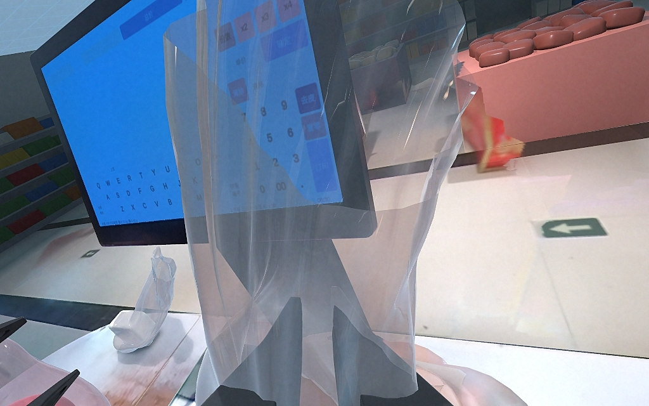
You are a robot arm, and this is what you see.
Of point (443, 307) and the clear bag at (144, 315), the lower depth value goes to the clear bag at (144, 315).
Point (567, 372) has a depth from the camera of seventeen inches.
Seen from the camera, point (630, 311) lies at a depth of forty-five inches.
